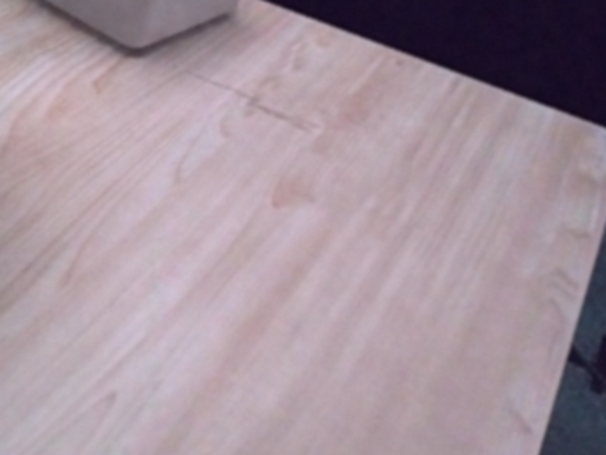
(1) Find the real distance, not the image one, between the spot at column 495, row 115 and the spot at column 141, row 138.
A) 108 centimetres B) 55 centimetres C) 28 centimetres D) 14 centimetres
Solution: C)
(2) Find the real distance, not the image one, between the spot at column 388, row 293 and the spot at column 507, row 300.
A) 7 centimetres B) 10 centimetres C) 15 centimetres
Solution: A)
(3) Find the real distance, not the image one, between the spot at column 170, row 176 and the spot at column 6, row 429.
A) 20 centimetres B) 14 centimetres
Solution: A)
(4) For the spot at column 154, row 0 and the spot at column 170, row 176, which is farther from the camera?
A) the spot at column 154, row 0 B) the spot at column 170, row 176
Solution: A)
(5) Am I right that the spot at column 388, row 293 is closer to the camera than the spot at column 495, row 115, or not?
A) Yes B) No
Solution: A)
(6) Is the camera closer to the spot at column 6, row 429 than to the spot at column 507, row 300?
A) Yes B) No
Solution: A)
